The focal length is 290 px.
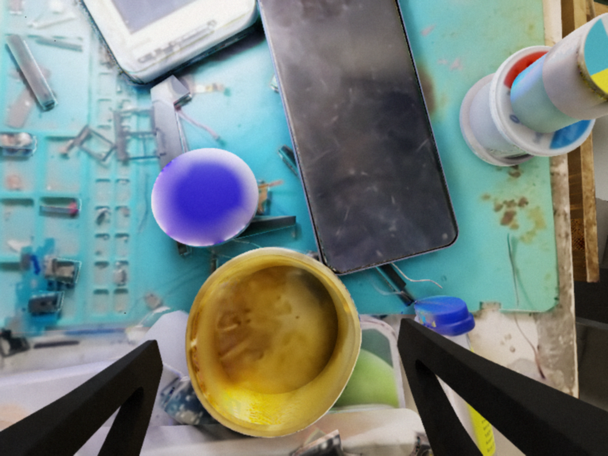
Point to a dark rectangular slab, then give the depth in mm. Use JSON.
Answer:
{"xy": [421, 91], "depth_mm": 161}

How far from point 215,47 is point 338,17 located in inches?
2.71

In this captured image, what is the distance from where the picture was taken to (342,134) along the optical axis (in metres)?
0.153

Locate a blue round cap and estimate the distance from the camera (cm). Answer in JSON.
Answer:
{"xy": [188, 213], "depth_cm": 13.6}

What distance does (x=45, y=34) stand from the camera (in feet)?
0.513

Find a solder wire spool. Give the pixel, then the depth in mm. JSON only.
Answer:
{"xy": [495, 131], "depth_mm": 155}

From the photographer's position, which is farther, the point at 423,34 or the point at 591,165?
the point at 591,165

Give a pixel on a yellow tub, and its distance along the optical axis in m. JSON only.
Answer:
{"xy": [302, 332], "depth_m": 0.145}

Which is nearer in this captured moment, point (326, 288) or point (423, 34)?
point (326, 288)

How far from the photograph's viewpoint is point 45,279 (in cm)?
15.0

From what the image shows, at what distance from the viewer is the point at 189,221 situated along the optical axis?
0.441 ft

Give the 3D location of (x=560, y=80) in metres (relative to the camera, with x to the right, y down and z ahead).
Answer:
(0.103, -0.059, 0.118)

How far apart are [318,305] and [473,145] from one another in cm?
12.6

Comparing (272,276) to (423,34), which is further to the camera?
(423,34)

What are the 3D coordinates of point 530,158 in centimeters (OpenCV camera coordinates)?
(13.1, -4.0, 17.1)

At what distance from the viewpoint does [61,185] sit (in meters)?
0.153

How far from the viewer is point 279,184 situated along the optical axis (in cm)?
16.2

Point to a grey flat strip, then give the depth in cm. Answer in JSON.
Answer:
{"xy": [165, 125], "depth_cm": 15.5}

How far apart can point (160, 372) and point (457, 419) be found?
0.329 ft

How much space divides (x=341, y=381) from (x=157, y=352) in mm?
71

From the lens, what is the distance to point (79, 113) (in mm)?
156

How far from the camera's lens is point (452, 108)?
173 mm
